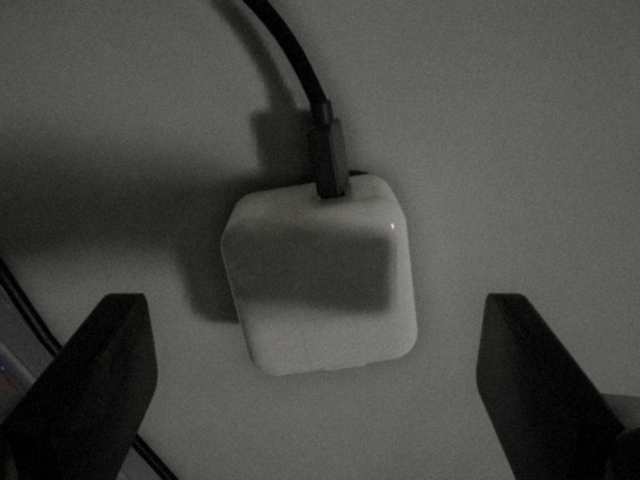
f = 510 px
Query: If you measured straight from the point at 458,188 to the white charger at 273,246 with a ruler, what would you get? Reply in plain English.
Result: Around 5.7 cm.
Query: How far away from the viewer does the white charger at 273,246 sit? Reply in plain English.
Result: It's roughly 11.7 cm from the lens.
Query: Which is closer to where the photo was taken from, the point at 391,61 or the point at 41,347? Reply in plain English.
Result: The point at 391,61.
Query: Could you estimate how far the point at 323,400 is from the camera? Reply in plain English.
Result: Maybe 16.9 cm.
